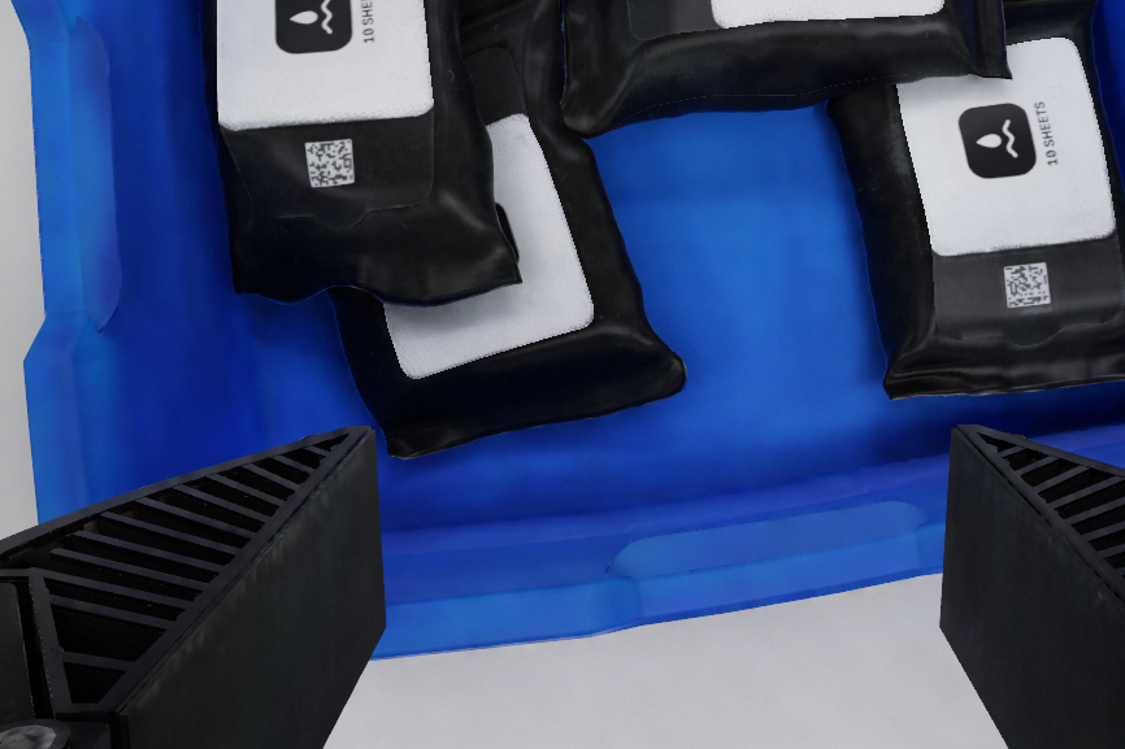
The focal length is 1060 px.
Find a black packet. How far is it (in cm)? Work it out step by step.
Position in the image: (967, 208)
Edges: (860, 223), (1119, 170)
Span in pixels = √((1119 − 860)² + (223 − 170)²) = 264 px
Actual span ≈ 7.4 cm
Distance = focal length × actual span ÷ span in pixels = 1060 × 7.4 ÷ 264 = 29.7 cm
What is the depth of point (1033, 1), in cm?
32.8
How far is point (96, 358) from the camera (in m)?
0.242
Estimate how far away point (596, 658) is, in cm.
30.5
